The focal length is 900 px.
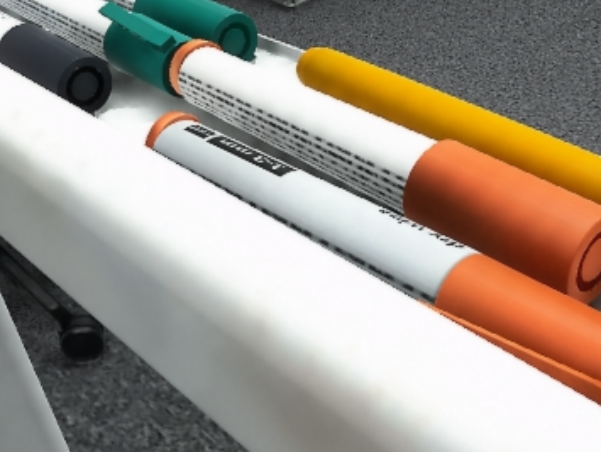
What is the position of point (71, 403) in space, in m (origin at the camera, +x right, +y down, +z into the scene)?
(-0.315, 0.244, 1.247)

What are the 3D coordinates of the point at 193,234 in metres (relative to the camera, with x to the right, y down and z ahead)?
(-0.021, 0.002, 0.177)

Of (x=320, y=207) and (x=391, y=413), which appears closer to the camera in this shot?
(x=391, y=413)

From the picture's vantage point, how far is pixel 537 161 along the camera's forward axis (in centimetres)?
19.5

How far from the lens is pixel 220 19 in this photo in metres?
0.266

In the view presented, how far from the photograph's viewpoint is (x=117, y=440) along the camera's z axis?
118.4 centimetres

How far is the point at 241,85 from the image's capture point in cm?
23.3

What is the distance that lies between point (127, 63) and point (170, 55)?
20 mm

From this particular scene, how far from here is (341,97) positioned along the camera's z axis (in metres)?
0.240

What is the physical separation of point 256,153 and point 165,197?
29mm

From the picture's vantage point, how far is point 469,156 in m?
0.188

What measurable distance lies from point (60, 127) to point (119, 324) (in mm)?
50

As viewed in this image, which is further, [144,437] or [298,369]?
[144,437]

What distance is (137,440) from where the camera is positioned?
1.180 m

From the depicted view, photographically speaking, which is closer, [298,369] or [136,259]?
[298,369]

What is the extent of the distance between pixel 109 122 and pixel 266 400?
0.399 feet

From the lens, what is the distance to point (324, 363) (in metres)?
0.150
